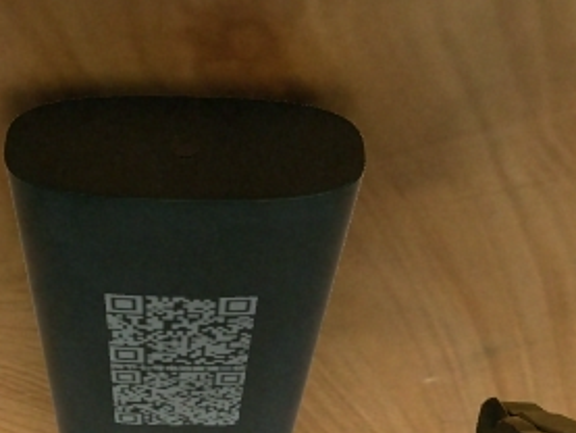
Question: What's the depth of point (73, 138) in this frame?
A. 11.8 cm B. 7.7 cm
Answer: A

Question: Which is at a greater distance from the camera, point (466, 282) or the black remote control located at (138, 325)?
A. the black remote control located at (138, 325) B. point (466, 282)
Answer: B

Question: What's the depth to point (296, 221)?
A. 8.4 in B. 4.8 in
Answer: B

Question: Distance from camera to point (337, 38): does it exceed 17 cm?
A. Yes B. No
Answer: B

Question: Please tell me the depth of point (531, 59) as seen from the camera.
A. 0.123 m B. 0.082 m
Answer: A

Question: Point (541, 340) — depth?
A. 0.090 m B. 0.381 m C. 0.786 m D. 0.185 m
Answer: D

